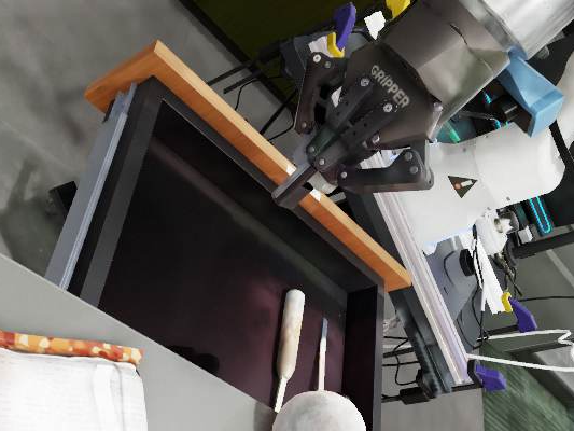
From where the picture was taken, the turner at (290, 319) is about 821 millimeters away.
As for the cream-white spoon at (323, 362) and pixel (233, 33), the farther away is pixel (233, 33).
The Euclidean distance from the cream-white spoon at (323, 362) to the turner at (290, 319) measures 86 millimeters.
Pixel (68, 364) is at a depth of 407 millimeters.
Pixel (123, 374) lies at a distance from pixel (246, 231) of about 411 millimeters.
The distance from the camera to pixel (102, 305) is 626 millimeters.
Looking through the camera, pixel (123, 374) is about 436 millimeters away.
